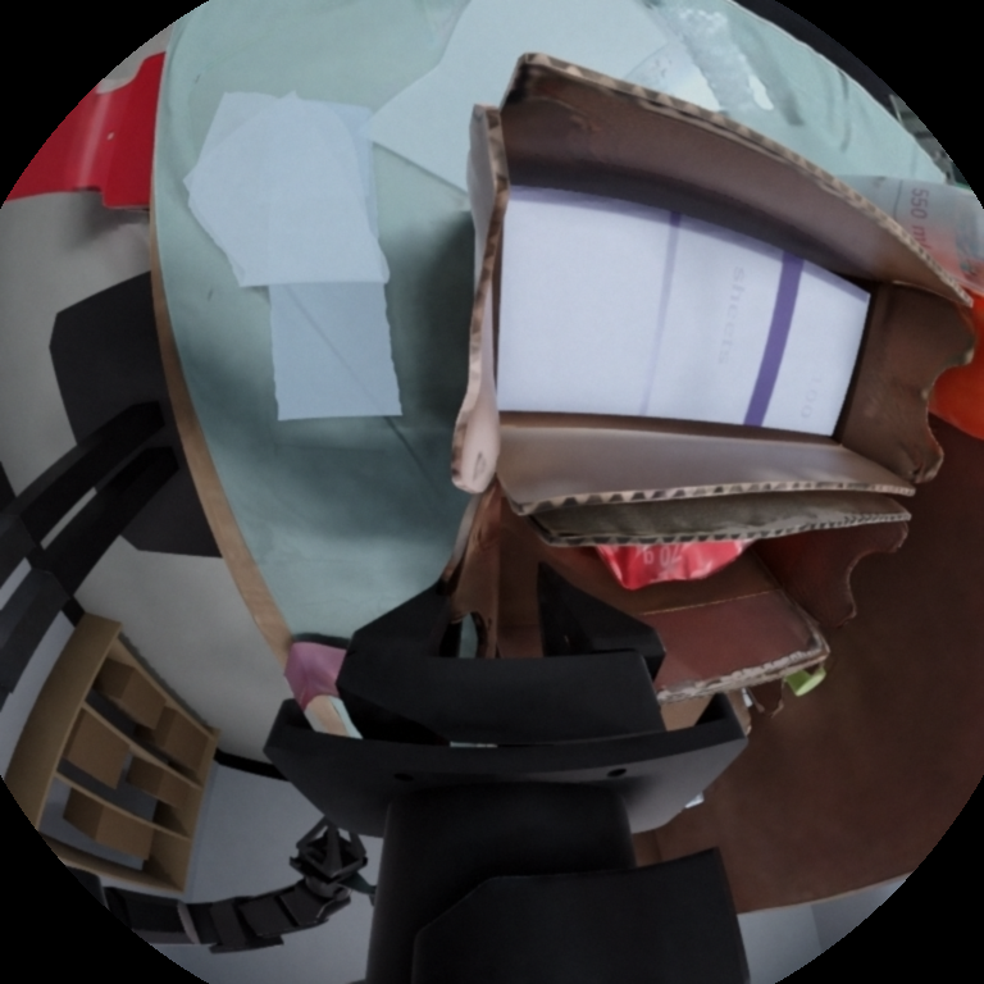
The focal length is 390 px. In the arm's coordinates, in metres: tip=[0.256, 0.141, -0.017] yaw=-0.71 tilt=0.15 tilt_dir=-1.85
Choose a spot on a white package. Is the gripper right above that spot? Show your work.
White package: at (639, 347)
Where the gripper would land: (498, 552)
Offset right in the picture ≈ 0.056 m
Offset up in the picture ≈ 0.089 m
Picture right, in the arm's axes = (cos(yaw), sin(yaw)) = (cos(-0.71), sin(-0.71)) = (0.758, -0.652)
Picture up, in the arm's axes = (-sin(yaw), cos(yaw)) = (0.652, 0.758)
Move = offset right · picture right + offset up · picture up = 0.056 · (0.758, -0.652) + 0.089 · (0.652, 0.758) = (0.100, 0.031) m
Target = tip + move = (0.256, 0.141) + (0.100, 0.031) = (0.356, 0.172) m
Length of the move = √(0.100² + 0.031²) = 0.105 m
Lined up (within 0.02 m)? 0.105 ≥ 0.02, so no
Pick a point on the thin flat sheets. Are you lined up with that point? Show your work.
Thin flat sheets: at (281, 201)
Where the gripper would land: (498, 552)
Offset right in the picture ≈ -0.121 m
Offset up in the picture ≈ 0.170 m
Picture right, in the arm's axes = (cos(yaw), sin(yaw)) = (cos(-0.71), sin(-0.71)) = (0.758, -0.652)
Picture up, in the arm's axes = (-sin(yaw), cos(yaw)) = (0.652, 0.758)
Move = offset right · picture right + offset up · picture up = -0.121 · (0.758, -0.652) + 0.170 · (0.652, 0.758) = (0.019, 0.208) m
Target = tip + move = (0.256, 0.141) + (0.019, 0.208) = (0.275, 0.349) m
Length of the move = √(0.019² + 0.208²) = 0.209 m
Lined up (within 0.02 m)? 0.209 ≥ 0.02, so no
